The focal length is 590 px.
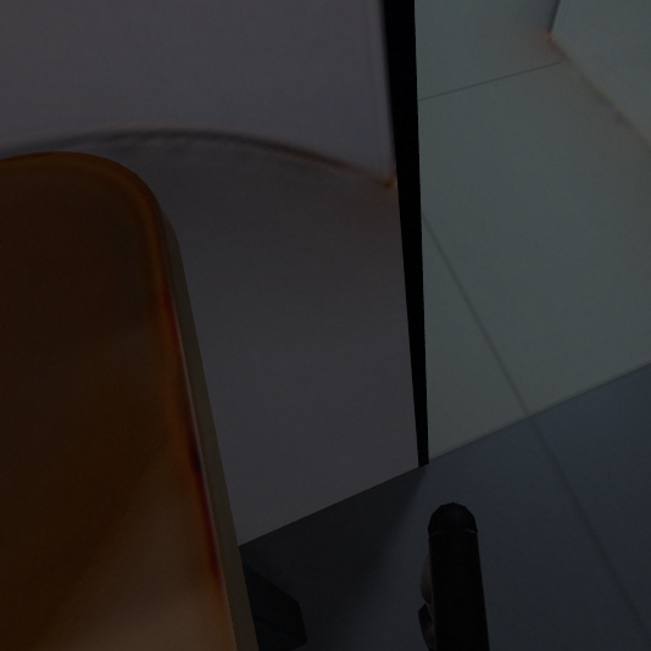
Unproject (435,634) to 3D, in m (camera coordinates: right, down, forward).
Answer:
(0.014, 0.034, 0.073)

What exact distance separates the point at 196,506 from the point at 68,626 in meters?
0.040

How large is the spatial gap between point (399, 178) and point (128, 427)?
0.792ft

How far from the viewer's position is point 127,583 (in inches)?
7.72

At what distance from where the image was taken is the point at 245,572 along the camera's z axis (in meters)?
0.631

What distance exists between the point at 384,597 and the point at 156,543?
0.749m

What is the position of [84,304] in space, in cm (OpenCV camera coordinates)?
(-8.7, -1.2, 24.7)

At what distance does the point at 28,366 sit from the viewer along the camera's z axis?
0.779 feet

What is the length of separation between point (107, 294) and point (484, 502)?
778 mm

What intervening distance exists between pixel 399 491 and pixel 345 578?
131 millimetres

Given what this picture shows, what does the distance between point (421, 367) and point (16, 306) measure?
45.8 centimetres

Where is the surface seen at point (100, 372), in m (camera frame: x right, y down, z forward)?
(-0.075, 0.013, 0.232)

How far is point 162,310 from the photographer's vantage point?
240 millimetres

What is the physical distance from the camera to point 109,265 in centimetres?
25.5

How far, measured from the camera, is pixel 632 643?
79.0 centimetres

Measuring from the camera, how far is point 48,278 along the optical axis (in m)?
0.256

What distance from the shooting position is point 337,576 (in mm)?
899

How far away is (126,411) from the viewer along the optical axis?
0.222m
